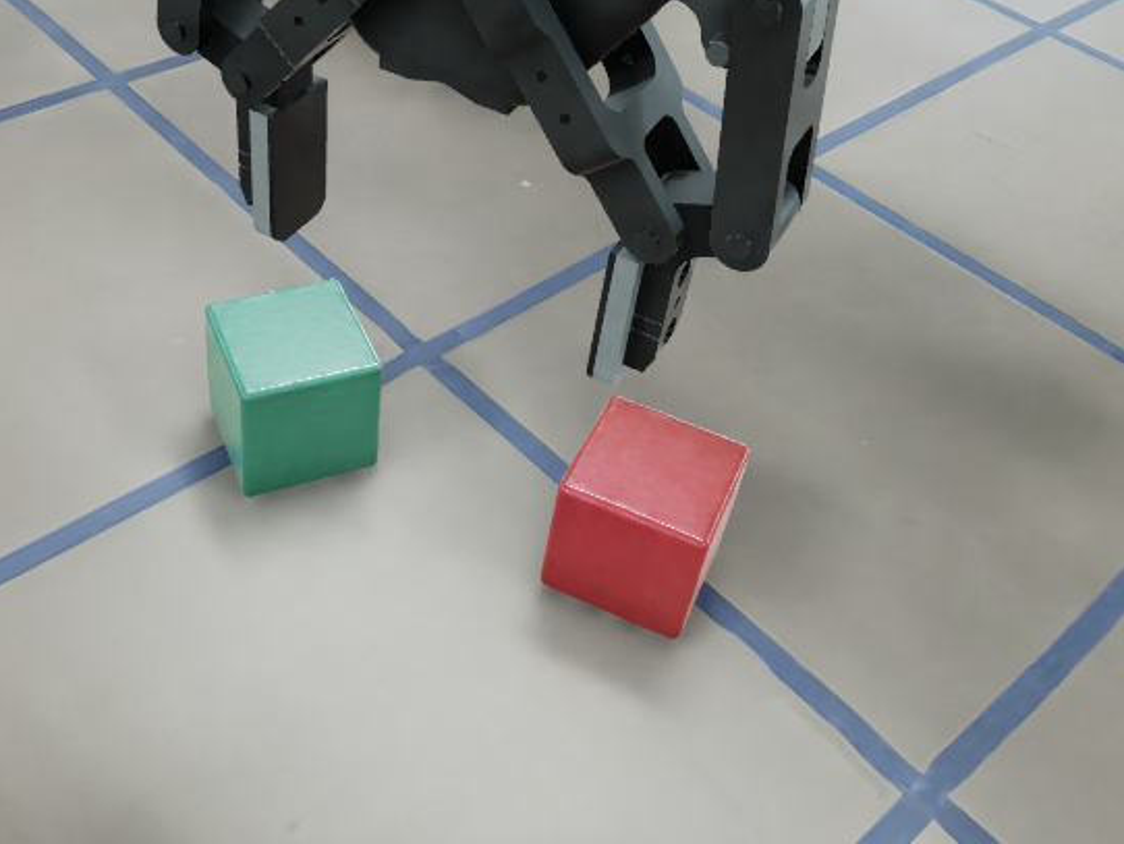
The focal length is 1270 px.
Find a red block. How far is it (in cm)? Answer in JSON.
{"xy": [616, 496], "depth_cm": 39.0}
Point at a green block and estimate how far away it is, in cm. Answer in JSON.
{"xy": [314, 386], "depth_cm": 41.8}
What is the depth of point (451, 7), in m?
0.25
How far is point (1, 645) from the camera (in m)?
0.39
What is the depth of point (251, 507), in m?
0.44
